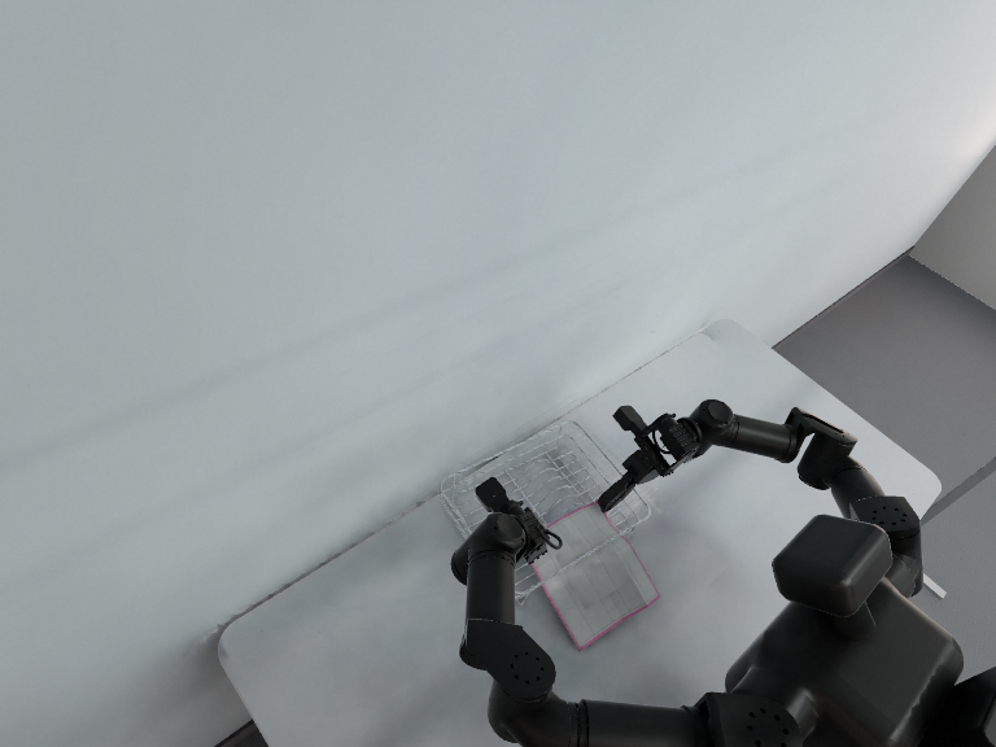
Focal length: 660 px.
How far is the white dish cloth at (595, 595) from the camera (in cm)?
147.5
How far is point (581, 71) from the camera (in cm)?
89.1
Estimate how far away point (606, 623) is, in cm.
139.0
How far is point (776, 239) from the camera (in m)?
2.056
